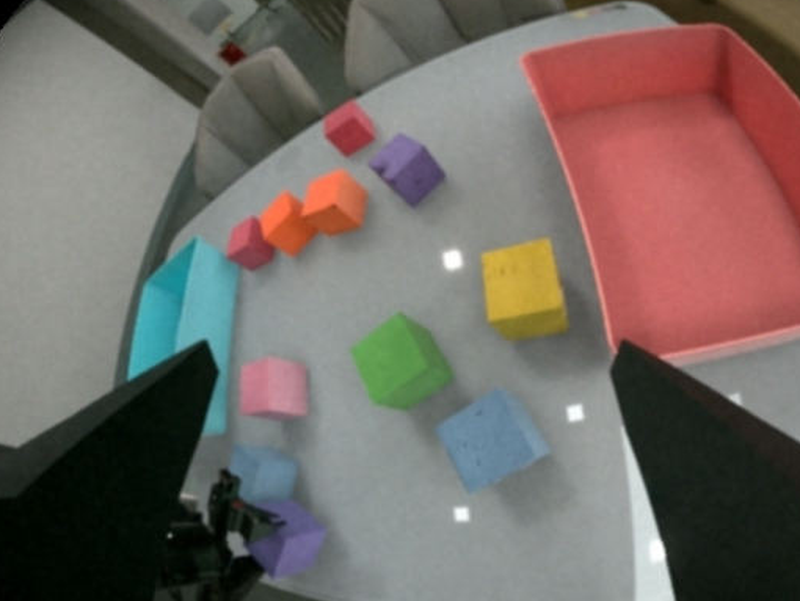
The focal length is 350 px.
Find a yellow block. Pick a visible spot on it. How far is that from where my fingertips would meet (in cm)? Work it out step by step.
Where the fingertips would meet: at (412, 366), depth ~ 7.7 cm
Yellow block: at (535, 273), depth ~ 25.9 cm
Ahead = object depth - fingertip depth = 25.9 - 7.7 = 18.2 cm
Right of the fingertips ~ 9.1 cm
Down from the fingertips ~ -5.0 cm
Distance = sqrt(ahead**2 + right**2 + down**2) = sqrt(18.2**2 + 9.1**2 + (-5.0)**2) = 21.0 cm
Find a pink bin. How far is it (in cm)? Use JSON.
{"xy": [672, 181], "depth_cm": 27.0}
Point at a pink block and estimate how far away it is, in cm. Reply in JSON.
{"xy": [265, 377], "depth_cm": 36.9}
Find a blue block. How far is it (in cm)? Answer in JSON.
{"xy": [501, 424], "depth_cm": 24.1}
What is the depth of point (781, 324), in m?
0.19
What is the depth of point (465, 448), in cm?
24.8
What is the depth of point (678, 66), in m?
0.24
